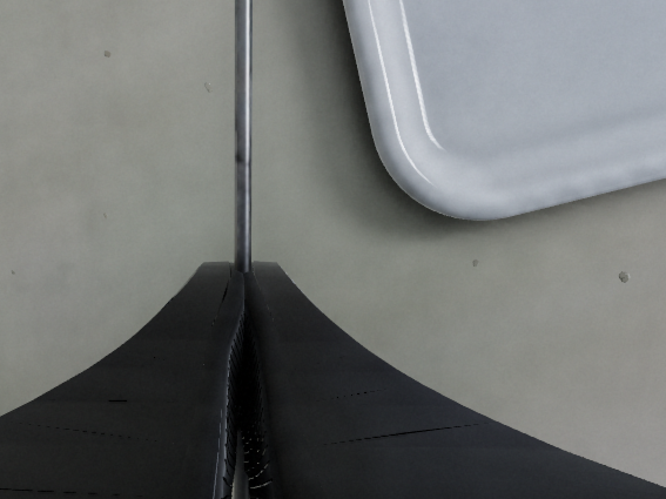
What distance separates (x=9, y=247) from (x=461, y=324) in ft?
0.463

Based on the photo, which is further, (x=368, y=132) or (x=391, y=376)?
(x=368, y=132)

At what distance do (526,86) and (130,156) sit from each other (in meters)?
0.118

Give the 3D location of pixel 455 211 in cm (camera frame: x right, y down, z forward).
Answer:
(3.2, -1.1, 15.5)

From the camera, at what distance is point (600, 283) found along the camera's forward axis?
0.179 meters

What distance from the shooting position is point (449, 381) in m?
0.174

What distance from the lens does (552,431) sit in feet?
0.595

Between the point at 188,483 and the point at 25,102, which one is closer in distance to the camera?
the point at 188,483

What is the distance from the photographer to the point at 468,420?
4.2cm

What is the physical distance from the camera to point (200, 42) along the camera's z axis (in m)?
0.149

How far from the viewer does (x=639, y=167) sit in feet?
0.535

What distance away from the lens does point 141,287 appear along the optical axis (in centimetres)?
15.3

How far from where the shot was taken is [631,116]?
17.1 cm

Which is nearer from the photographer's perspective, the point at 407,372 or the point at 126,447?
the point at 126,447

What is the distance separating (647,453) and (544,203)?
9.2cm

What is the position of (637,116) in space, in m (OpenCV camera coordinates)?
(0.085, -0.039, 0.171)

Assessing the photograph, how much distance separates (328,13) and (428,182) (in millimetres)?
58
